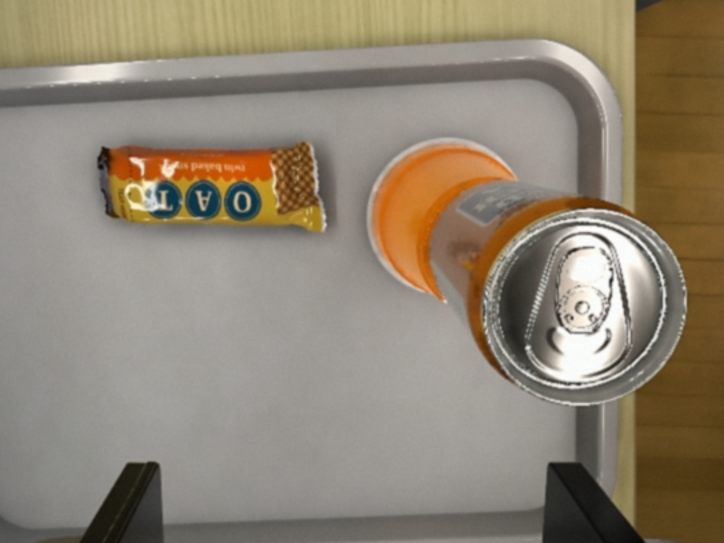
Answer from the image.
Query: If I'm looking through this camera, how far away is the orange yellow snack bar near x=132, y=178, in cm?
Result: 37.2 cm
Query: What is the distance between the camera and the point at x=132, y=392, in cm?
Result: 42.2 cm
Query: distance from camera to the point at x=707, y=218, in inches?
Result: 45.2 in
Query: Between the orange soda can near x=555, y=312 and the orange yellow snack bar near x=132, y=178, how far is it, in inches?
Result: 10.3 in
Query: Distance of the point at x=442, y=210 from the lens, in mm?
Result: 286 mm
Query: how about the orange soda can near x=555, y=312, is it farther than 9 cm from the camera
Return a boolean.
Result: true
